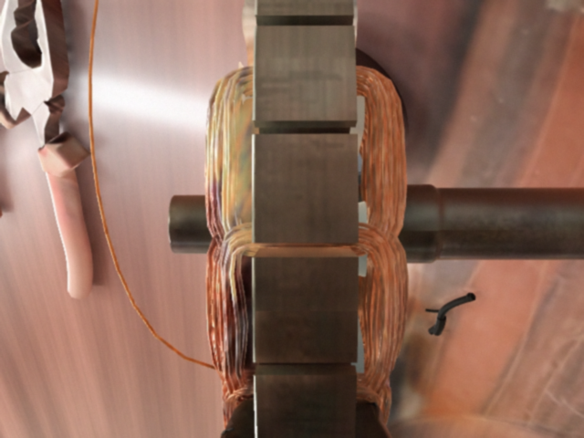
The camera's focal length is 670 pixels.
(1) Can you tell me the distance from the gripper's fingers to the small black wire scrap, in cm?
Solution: About 18.0 centimeters.
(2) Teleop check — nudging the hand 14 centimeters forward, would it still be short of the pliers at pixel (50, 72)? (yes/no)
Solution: yes
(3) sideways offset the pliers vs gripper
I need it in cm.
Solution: My estimate is 11.0 centimeters to the left.
